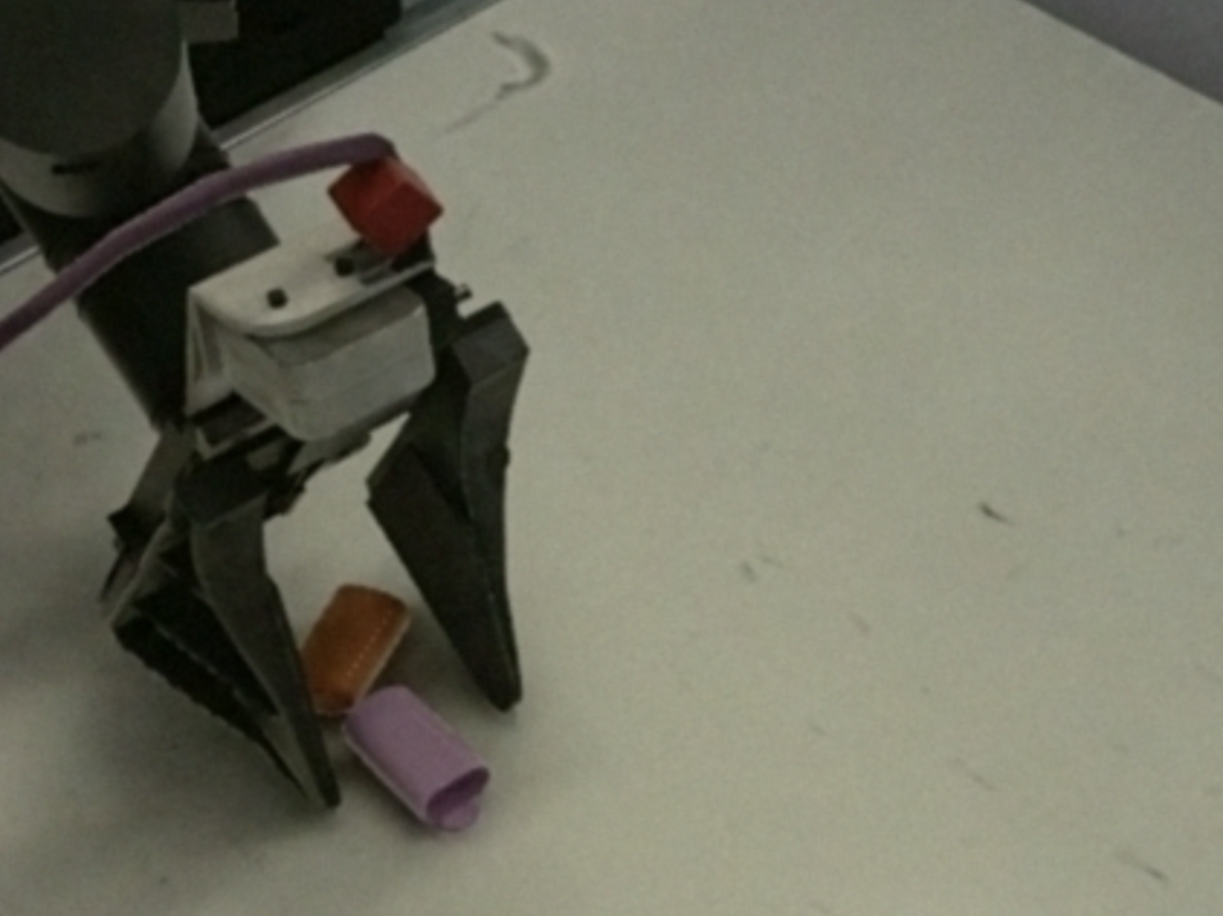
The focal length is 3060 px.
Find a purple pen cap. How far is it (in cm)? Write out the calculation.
Pixel: (401, 749)
Edges: (362, 699), (481, 817)
Apparent size = √((481 − 362)² + (817 − 699)²) = 168 px
True size ≈ 4.8 cm
Depth = focal length × true size ÷ apparent size = 3060 × 4.8 ÷ 168 = 87.4 cm
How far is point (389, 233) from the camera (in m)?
0.74
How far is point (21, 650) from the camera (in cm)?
89.6
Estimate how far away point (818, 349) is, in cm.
100.2
